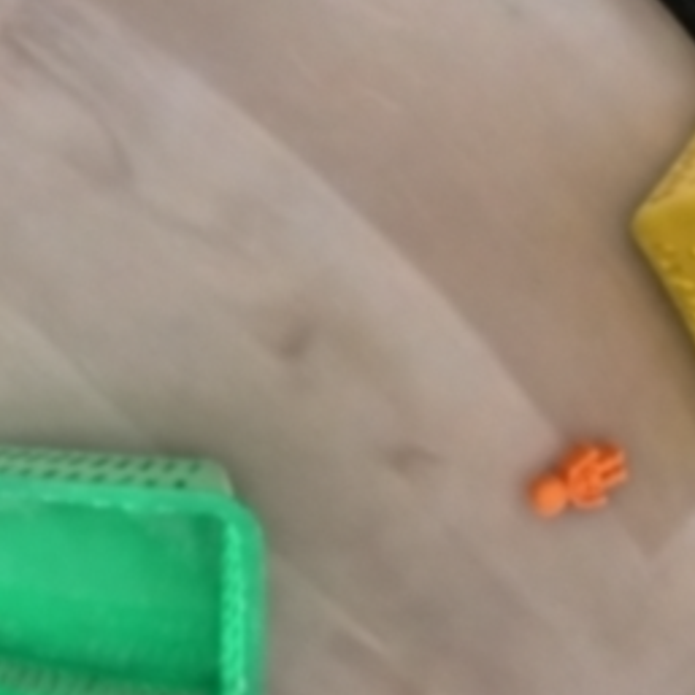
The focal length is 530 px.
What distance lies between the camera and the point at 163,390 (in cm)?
15.2

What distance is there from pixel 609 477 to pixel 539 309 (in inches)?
2.35

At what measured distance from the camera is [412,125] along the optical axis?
152 millimetres

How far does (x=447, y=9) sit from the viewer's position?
14.9 cm

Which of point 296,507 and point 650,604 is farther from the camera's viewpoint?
point 650,604

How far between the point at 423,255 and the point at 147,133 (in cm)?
9.1

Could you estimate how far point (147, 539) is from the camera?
0.154 metres

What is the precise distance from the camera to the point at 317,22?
0.145 meters

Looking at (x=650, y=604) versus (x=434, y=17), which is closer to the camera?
(x=434, y=17)

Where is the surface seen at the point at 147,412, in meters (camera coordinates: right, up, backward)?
(-0.061, -0.020, -0.152)

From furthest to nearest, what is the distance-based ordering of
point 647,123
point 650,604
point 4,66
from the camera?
point 650,604, point 647,123, point 4,66

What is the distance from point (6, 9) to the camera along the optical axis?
0.131m

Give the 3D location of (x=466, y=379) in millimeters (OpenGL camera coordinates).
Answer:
(37, -10, -162)

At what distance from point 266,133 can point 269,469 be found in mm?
102

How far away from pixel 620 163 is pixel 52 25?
19.6cm

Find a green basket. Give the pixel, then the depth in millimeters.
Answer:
(131, 563), 155 millimeters

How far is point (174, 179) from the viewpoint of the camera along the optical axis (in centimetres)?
14.6

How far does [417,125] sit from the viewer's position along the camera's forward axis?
0.152m
